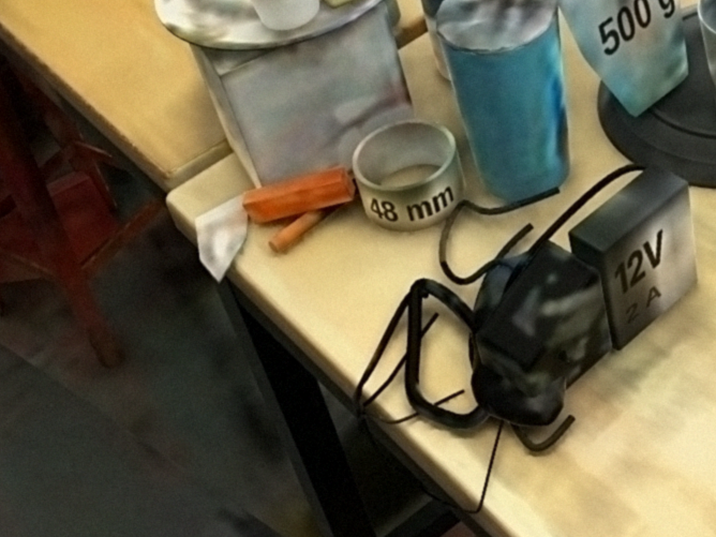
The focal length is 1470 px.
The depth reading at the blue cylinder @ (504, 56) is one hundred thirteen centimetres.
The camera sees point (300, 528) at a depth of two hundred twenty-six centimetres.
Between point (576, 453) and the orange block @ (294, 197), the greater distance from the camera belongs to the orange block @ (294, 197).
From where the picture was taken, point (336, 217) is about one hundred twenty-nine centimetres away.
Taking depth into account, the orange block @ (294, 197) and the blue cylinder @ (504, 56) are twenty-five centimetres apart.
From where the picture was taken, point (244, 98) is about one hundred twenty-three centimetres away.
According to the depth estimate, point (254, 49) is one hundred nineteen centimetres from the camera.
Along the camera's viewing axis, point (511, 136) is one hundred nineteen centimetres out.
